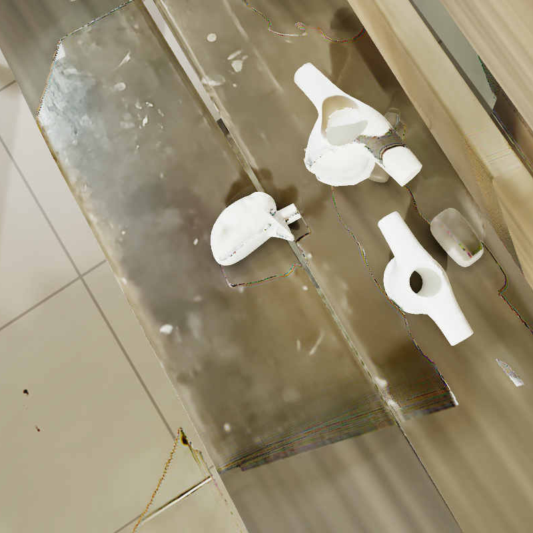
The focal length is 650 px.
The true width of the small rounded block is 0.038 metres.
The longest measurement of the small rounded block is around 0.066 metres.
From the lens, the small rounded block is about 0.711 metres away.
